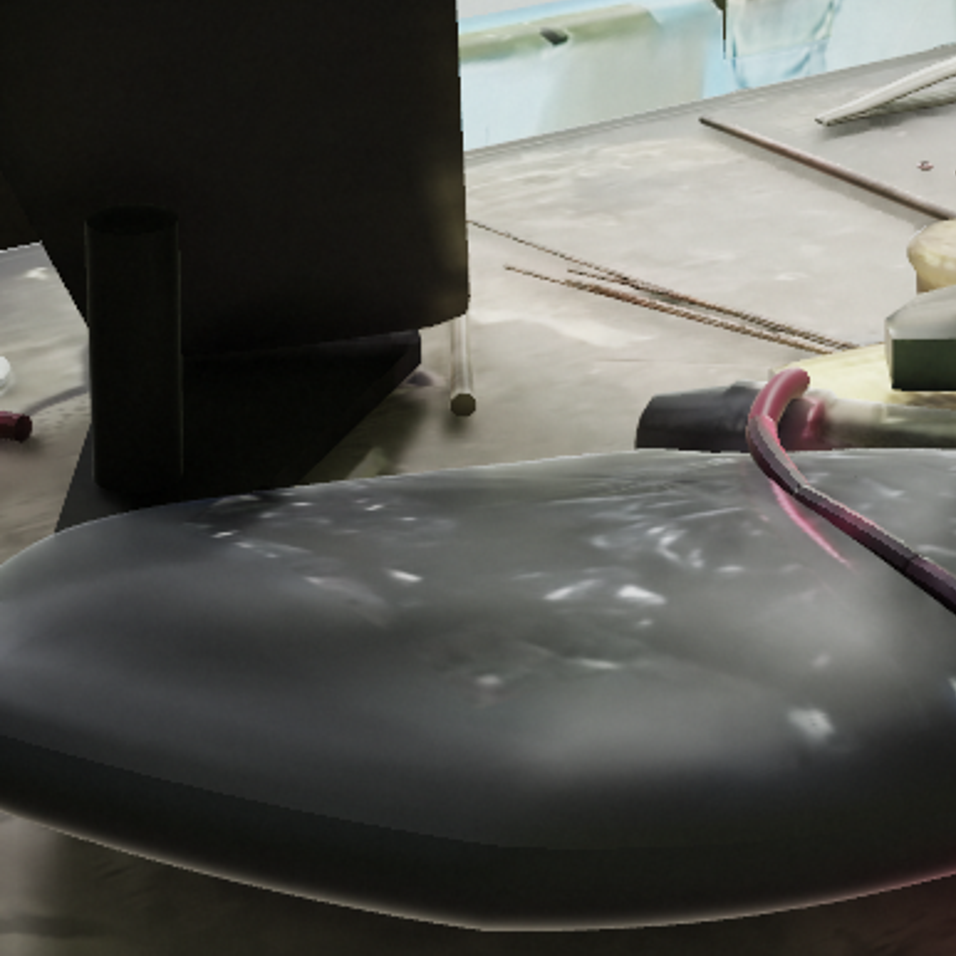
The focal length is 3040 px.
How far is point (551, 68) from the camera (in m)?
1.07
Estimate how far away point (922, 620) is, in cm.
50.3
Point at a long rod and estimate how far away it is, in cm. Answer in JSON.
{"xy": [825, 169], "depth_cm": 82.3}
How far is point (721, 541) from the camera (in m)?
0.53
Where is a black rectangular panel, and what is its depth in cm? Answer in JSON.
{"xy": [253, 216], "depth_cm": 63.2}
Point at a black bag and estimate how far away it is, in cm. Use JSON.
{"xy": [655, 714], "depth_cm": 46.2}
